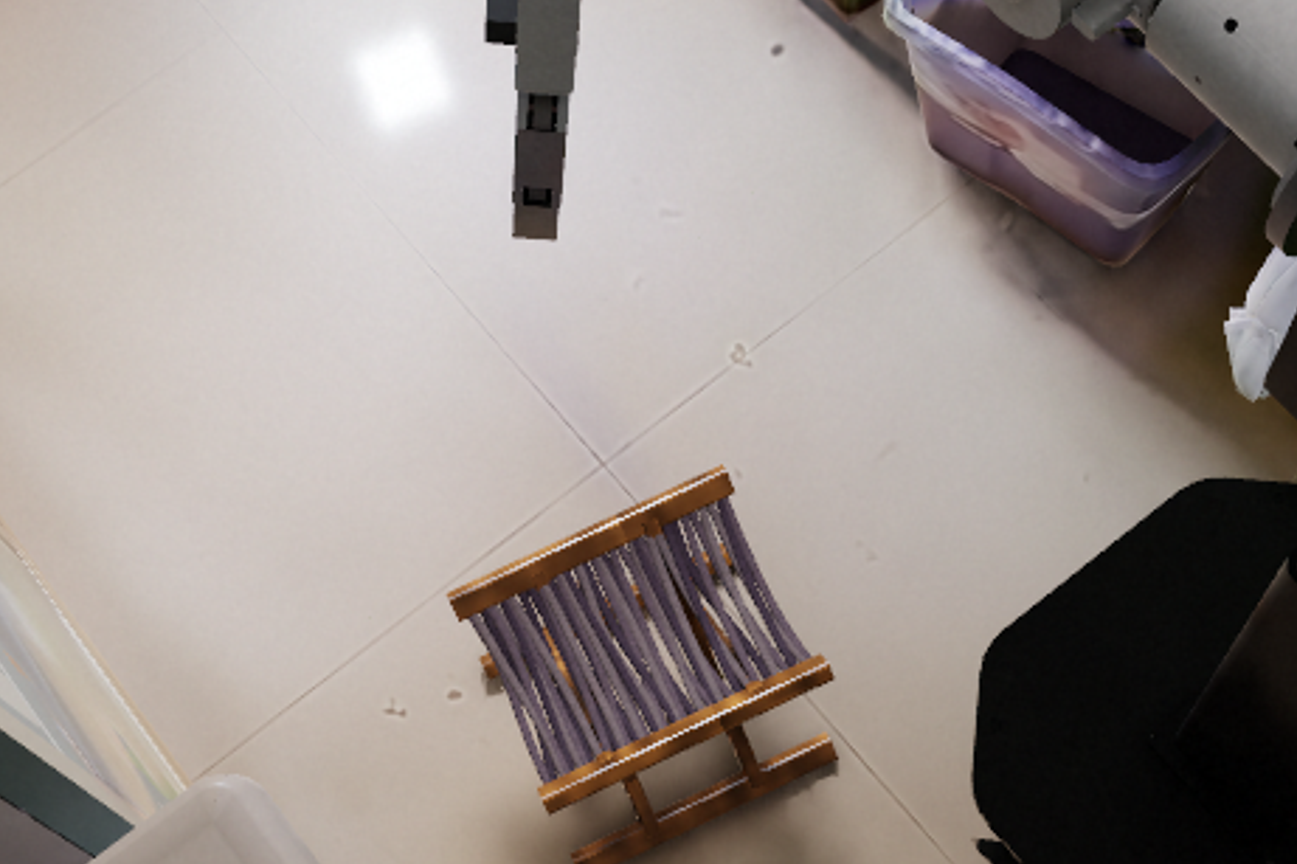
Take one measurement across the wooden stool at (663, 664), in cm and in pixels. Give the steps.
Real span ≈ 29.2 cm
Endpoints: (520, 734), (778, 610)
Span in pixels = √((778 - 520)² + (734 - 610)²) = 286 px
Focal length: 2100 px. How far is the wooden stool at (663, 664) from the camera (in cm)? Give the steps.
Distance = focal length · real span / span in pixels = 2100 · 29.2 / 286 = 214.4 cm
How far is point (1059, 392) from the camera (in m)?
2.471
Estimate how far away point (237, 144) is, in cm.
267.6
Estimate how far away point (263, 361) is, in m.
2.574
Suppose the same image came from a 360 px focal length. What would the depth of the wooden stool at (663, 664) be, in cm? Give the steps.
Distance = focal length · real span / span in pixels = 360 · 29.2 / 286 = 36.8 cm
